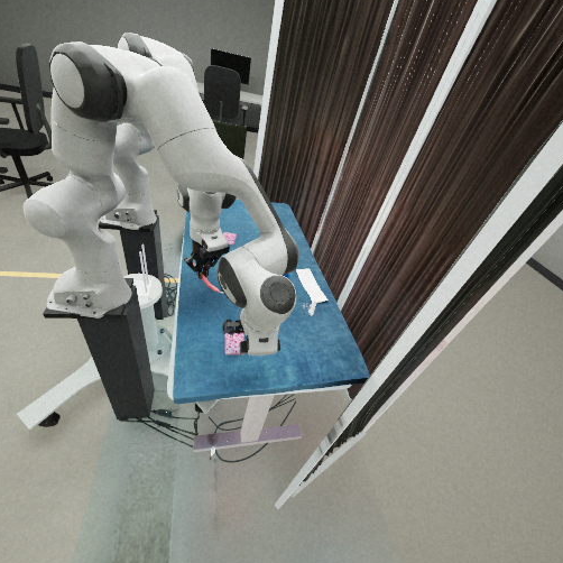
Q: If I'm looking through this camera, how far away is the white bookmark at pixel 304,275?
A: 1.211m
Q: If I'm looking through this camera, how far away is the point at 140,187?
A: 1.139m
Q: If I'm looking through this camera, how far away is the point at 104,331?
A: 0.914m
